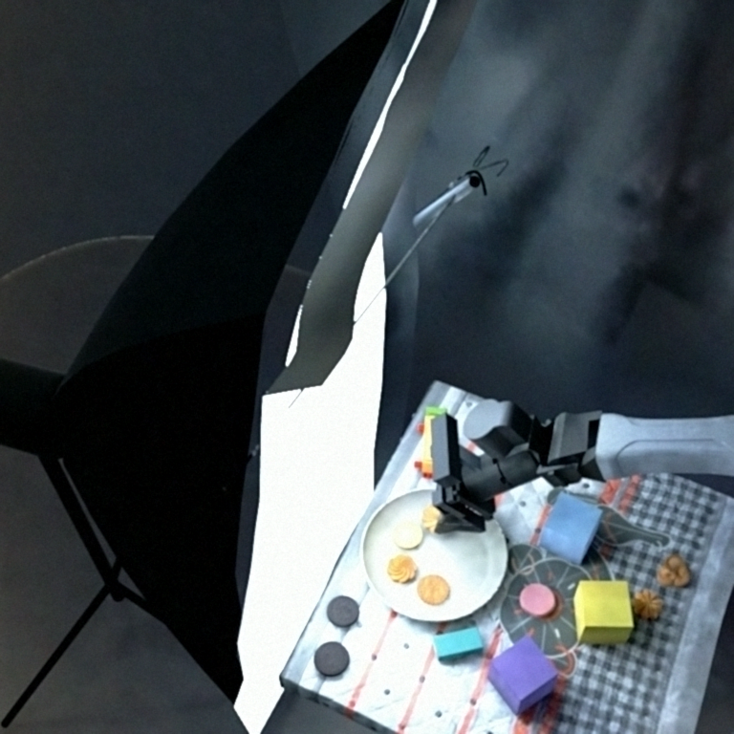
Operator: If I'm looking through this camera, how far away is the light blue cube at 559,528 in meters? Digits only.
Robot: 1.4
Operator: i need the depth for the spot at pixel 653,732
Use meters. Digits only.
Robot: 1.3
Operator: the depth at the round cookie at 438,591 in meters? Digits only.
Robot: 1.4
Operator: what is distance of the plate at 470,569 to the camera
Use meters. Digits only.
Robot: 1.4
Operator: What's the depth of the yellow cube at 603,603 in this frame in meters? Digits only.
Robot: 1.3
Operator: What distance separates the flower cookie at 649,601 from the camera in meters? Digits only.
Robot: 1.4
